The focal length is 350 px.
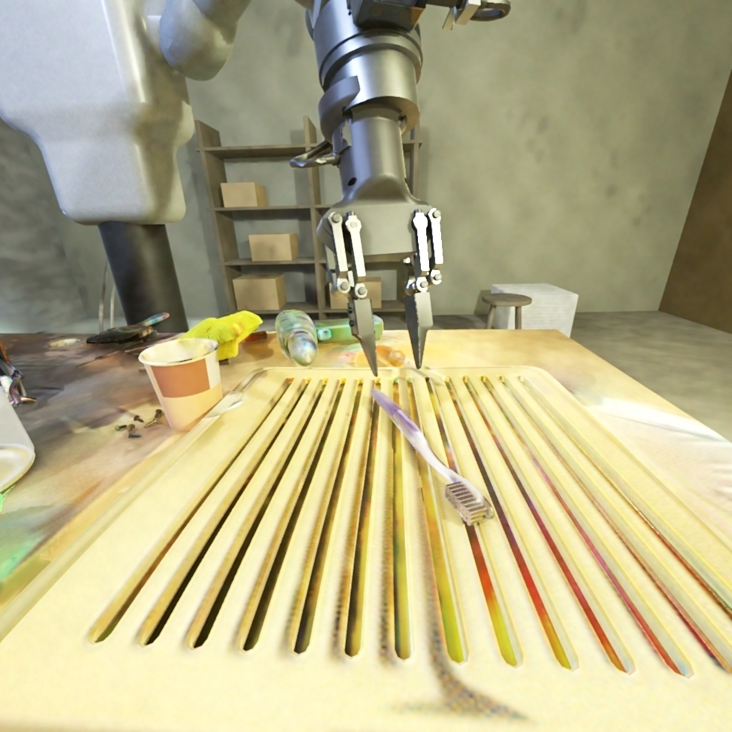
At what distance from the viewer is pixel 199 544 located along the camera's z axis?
0.636 feet

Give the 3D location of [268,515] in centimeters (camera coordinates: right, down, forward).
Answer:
(-6.0, 9.1, 21.2)

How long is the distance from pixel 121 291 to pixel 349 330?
22.04 inches

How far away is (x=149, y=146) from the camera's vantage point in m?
0.675

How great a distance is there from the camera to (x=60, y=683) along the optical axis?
13.3 cm

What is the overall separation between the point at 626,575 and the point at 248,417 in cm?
29.2

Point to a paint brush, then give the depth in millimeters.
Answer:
[111, 334], 616 millimeters

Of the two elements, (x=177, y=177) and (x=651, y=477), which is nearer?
(x=651, y=477)

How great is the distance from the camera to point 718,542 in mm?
187

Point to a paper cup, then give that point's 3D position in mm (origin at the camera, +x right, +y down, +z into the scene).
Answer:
(184, 387), at (-182, 22, 347)

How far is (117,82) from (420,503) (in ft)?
2.712

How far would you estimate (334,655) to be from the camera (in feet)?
0.461

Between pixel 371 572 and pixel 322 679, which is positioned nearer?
pixel 322 679

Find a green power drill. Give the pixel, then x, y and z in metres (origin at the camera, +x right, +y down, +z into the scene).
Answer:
(295, 335), at (-0.100, -0.043, 0.492)

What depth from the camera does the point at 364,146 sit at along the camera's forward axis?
238 millimetres

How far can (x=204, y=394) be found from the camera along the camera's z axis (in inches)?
14.31

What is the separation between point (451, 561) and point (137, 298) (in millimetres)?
854

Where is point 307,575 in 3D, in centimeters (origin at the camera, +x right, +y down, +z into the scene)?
(-2.9, 10.6, 17.5)

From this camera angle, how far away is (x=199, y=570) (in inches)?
6.94
